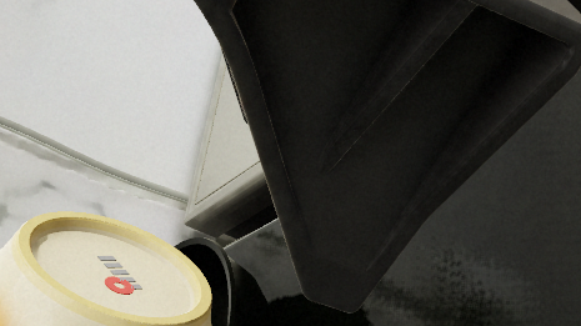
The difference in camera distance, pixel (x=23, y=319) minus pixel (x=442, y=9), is 61 millimeters.
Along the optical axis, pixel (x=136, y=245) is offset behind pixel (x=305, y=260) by 63 millimeters.
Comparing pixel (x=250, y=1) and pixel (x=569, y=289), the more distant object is pixel (x=569, y=289).
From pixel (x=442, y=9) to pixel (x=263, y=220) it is 802 millimeters.
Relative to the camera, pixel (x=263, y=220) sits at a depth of 1017 millimeters.
